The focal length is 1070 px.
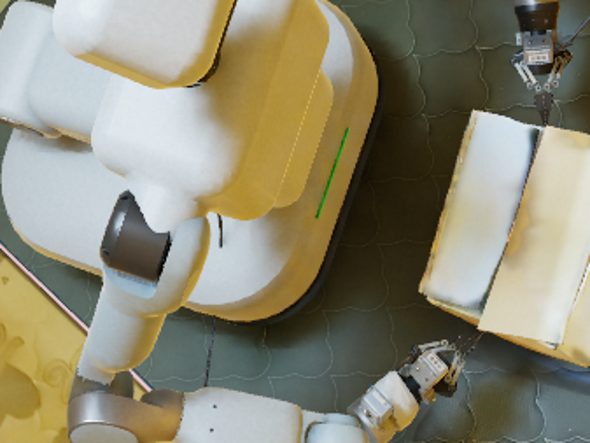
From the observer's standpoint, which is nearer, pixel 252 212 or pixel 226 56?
pixel 226 56

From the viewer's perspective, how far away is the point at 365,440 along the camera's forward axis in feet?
5.234

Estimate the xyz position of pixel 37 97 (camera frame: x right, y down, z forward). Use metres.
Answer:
(-0.409, -0.198, 1.682)

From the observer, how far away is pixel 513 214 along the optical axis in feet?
5.463

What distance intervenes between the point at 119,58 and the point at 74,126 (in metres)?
0.705

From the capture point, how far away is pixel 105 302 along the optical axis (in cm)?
133.1

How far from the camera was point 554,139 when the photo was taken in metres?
1.648

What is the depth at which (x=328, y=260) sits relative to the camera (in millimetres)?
1897

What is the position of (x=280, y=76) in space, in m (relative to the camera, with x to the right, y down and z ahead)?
(-0.017, -0.172, 1.271)

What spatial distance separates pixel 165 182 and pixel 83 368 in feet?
1.161

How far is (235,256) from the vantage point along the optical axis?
5.738ft

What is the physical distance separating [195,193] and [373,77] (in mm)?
718

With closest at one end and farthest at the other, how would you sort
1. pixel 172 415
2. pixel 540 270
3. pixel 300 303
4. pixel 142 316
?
pixel 142 316 < pixel 172 415 < pixel 540 270 < pixel 300 303

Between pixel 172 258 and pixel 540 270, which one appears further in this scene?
pixel 540 270

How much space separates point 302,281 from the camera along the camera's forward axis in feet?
5.982

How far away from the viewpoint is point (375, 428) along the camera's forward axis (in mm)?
1595

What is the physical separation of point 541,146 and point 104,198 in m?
0.722
